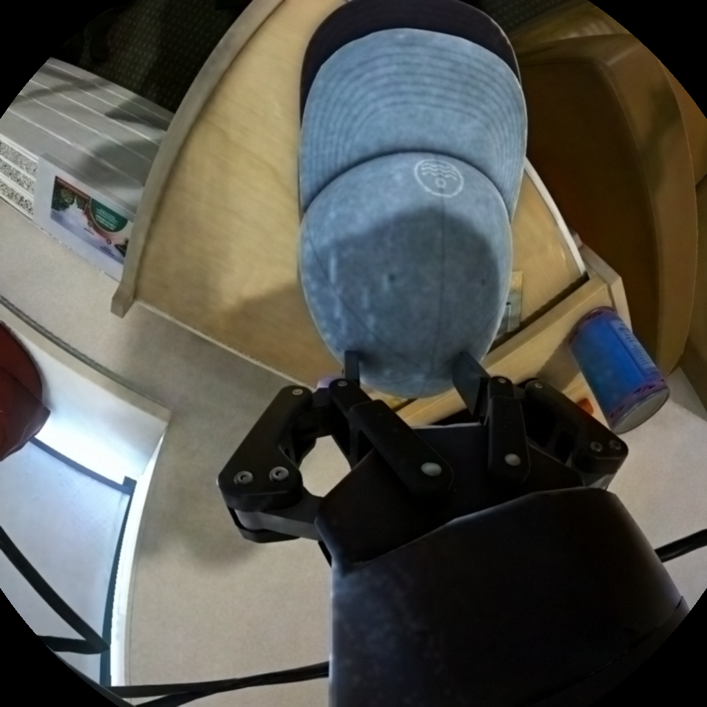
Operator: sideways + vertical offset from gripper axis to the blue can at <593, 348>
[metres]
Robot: It's 0.20 metres to the right and 0.01 metres down.
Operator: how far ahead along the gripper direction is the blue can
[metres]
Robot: I'd say 0.05 metres.
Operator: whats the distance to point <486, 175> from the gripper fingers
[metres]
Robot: I'd put it at 0.13 metres.
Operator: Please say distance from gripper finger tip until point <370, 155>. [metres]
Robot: Around 0.12 metres, I'd say.
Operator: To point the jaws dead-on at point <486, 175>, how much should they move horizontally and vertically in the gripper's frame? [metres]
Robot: To line the gripper up with point <486, 175> in its own frame, it should move 0.05 metres to the right and 0.12 metres up.
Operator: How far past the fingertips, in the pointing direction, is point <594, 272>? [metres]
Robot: Around 0.09 metres to go.
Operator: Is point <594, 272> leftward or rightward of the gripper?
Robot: Right, judging by the image.
